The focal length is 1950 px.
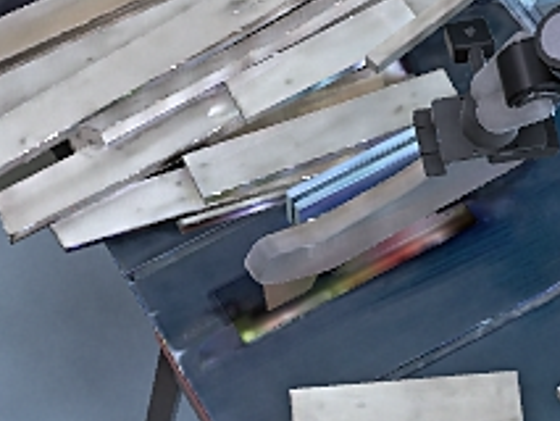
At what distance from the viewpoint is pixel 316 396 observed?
82.00 inches

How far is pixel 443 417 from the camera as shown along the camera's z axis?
2.063 metres

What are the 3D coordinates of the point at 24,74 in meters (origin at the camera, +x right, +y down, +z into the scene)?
(-0.303, -0.161, 2.313)

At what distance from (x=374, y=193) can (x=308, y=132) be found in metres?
0.181

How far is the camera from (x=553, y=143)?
6.181 ft

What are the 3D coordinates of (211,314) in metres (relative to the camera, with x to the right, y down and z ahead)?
(-0.076, 0.116, 2.178)

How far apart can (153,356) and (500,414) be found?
1065mm

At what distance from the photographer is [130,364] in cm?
303.0

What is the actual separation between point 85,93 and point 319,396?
1.556 ft

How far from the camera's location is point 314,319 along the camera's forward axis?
2169 mm

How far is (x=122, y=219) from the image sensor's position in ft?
7.277

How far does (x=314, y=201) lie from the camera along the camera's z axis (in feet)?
7.146

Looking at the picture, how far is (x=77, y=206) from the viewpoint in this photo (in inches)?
87.28
